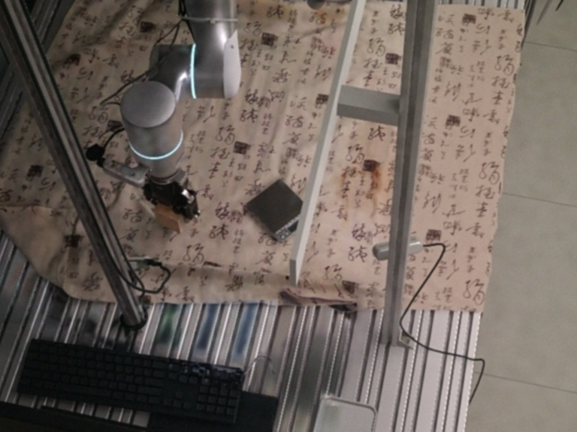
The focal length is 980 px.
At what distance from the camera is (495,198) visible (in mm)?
2206

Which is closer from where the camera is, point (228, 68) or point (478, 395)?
point (228, 68)

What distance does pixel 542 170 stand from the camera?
3.097 metres

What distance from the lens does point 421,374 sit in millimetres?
2037

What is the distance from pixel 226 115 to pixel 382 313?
23.86 inches

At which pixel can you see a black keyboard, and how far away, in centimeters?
(155, 387), 200.1 centimeters

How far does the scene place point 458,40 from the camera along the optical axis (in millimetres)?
2406

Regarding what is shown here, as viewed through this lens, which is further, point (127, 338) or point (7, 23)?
point (127, 338)

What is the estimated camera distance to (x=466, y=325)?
2072 mm

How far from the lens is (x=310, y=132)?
2.291 metres

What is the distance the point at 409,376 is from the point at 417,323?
0.387 ft

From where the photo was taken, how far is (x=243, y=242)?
2163 mm

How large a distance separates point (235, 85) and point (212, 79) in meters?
0.045

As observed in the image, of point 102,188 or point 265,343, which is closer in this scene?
point 265,343

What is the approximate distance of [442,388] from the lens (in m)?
2.011

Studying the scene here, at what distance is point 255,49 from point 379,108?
1171mm

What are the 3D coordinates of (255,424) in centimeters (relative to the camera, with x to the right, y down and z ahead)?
(-6.7, 42.1, 197.9)

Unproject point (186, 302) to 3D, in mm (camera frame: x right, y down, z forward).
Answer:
(-218, 186, 2100)
